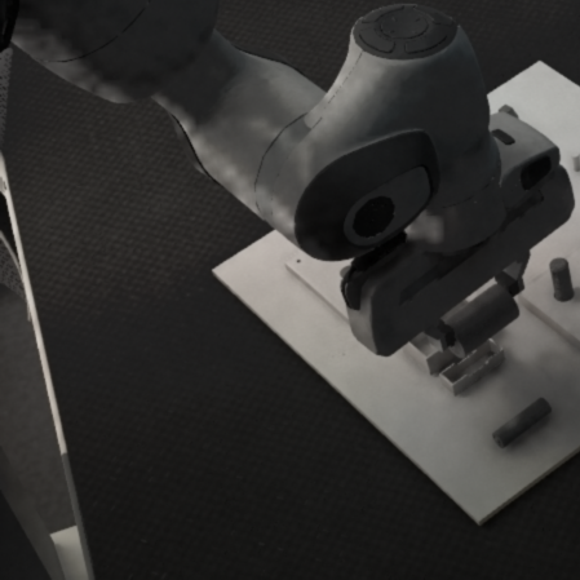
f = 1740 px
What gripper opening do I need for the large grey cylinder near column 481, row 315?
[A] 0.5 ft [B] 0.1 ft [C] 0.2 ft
B
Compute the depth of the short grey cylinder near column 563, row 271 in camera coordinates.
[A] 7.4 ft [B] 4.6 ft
B
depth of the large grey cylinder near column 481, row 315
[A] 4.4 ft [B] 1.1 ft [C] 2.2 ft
A
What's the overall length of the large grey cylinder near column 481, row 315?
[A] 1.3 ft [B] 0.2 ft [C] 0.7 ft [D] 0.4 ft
B
